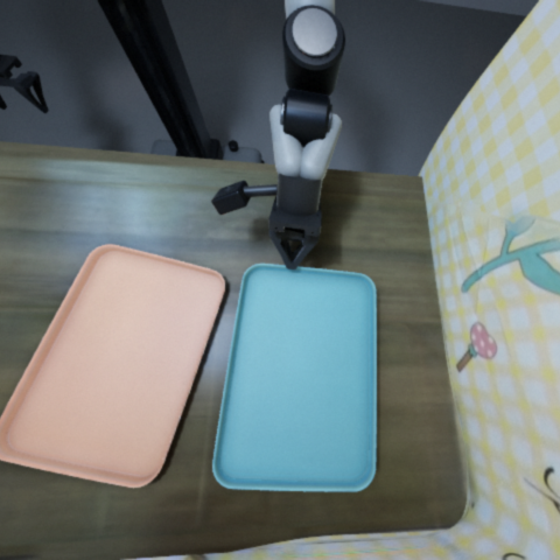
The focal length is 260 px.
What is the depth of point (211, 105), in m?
1.431
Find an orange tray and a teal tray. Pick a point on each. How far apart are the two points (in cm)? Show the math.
Orange tray: at (119, 406), depth ≈ 36.2 cm
Teal tray: at (272, 428), depth ≈ 35.9 cm
Offset in the image plane ≈ 21.8 cm
Depth offset = 36.2 − 35.9 = 0.3 cm
Distance = √(offset in the image plane² + depth offset²) = √(21.8² + 0.3²) = 21.8 cm
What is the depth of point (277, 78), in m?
1.542
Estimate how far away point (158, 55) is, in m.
0.645
